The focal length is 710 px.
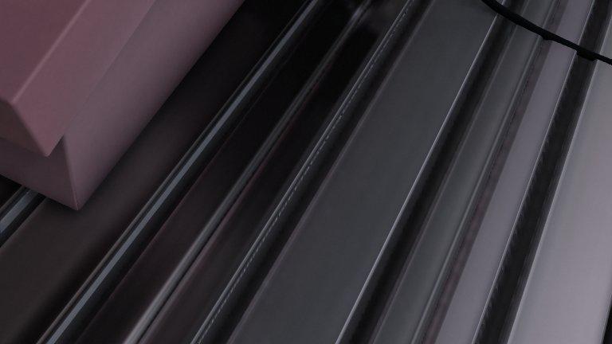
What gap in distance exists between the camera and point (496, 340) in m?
0.251

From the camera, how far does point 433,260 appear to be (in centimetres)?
25.3

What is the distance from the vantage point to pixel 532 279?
254 millimetres

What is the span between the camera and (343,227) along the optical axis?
255 mm

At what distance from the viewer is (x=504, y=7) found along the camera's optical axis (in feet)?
1.103

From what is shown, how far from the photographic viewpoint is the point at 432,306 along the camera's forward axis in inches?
9.54

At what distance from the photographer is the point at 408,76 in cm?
30.6

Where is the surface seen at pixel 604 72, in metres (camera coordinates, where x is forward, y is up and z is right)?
(0.326, 0.046, 0.137)

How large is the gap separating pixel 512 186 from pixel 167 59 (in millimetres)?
141

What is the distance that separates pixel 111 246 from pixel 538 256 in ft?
0.500

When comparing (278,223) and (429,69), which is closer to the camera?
(278,223)

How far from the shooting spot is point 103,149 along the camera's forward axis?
0.239 meters

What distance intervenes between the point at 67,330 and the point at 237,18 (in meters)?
0.151

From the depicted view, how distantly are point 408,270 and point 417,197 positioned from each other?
0.043 metres

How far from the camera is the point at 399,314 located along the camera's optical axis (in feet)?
0.781

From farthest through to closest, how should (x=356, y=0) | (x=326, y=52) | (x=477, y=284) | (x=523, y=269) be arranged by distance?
(x=356, y=0)
(x=326, y=52)
(x=523, y=269)
(x=477, y=284)

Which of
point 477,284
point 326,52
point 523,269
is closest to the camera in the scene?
point 477,284

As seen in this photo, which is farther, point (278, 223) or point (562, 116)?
point (562, 116)

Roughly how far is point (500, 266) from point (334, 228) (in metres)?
0.062

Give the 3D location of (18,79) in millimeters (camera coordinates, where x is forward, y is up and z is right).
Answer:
(178, 23, -72)

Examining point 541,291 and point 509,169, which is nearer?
point 541,291

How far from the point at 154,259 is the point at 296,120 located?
82 millimetres

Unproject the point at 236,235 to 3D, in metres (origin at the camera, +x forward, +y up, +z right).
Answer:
(0.247, -0.022, -0.024)
